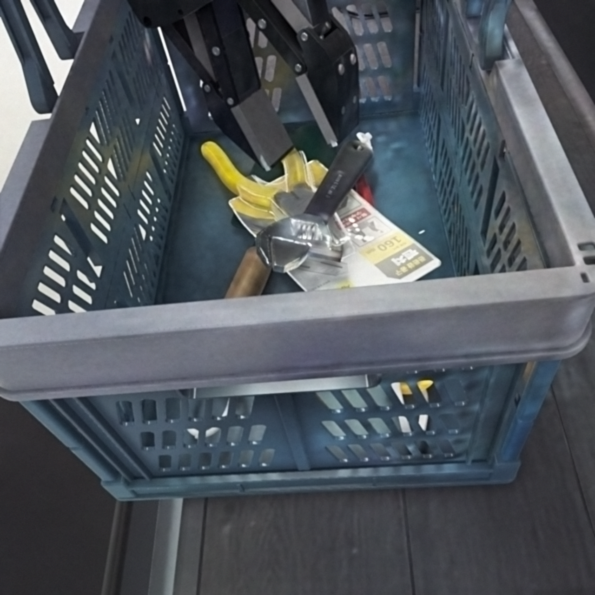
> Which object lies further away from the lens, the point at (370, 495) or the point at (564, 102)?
point at (564, 102)
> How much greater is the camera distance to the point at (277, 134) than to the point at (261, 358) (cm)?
15
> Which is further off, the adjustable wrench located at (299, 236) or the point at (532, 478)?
adjustable wrench located at (299, 236)
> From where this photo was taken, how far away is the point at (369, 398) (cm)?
22
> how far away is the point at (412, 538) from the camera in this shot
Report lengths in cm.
27
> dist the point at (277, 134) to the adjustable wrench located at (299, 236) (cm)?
6
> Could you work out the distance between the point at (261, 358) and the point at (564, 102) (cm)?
38
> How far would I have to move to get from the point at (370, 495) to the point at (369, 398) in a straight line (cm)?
8
